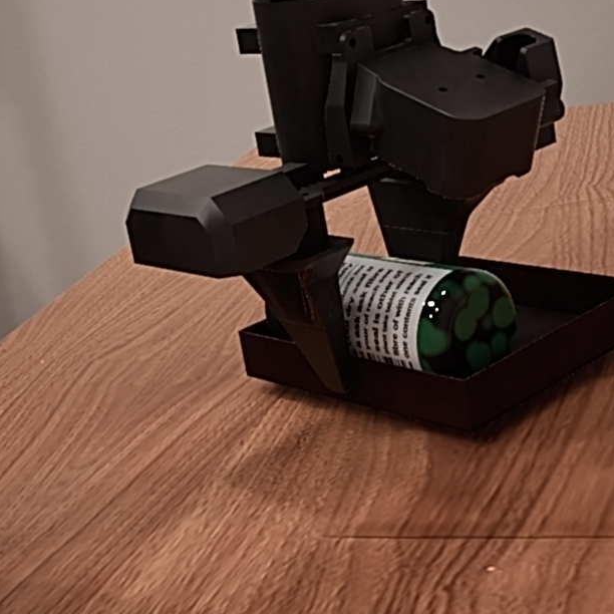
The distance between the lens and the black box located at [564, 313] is 59.8 cm.
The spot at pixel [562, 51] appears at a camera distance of 191.8 cm.
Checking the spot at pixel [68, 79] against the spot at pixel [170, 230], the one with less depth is the spot at pixel [170, 230].
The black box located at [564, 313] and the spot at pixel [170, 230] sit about 20.5 cm from each other.
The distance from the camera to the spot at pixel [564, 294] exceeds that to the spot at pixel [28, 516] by 7.9 cm.
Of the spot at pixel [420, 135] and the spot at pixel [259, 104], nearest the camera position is the spot at pixel [420, 135].
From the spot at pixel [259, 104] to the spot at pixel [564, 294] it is 152.8 cm.
